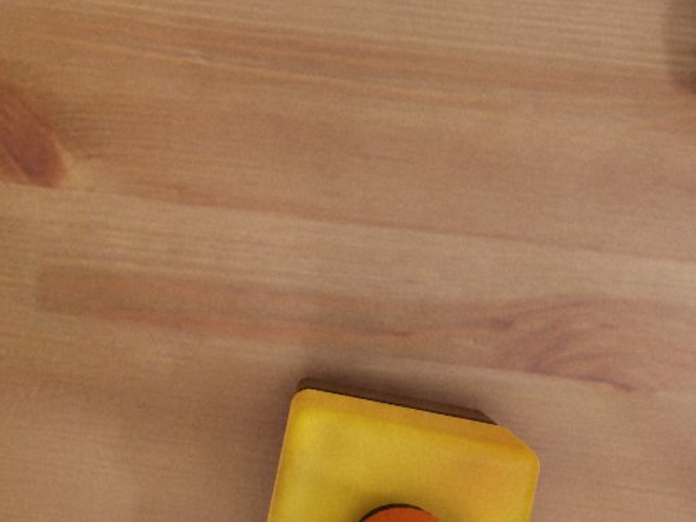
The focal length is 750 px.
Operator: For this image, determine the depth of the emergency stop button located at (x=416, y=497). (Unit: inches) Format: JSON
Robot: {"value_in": 8.6}
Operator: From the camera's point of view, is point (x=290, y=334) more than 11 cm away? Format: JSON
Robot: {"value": true}
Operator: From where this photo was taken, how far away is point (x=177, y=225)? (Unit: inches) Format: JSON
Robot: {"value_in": 11.0}
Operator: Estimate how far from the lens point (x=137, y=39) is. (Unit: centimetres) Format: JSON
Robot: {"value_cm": 27.8}
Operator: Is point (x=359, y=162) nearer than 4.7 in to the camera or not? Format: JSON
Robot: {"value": false}
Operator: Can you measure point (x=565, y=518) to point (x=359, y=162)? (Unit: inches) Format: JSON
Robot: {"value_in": 6.0}
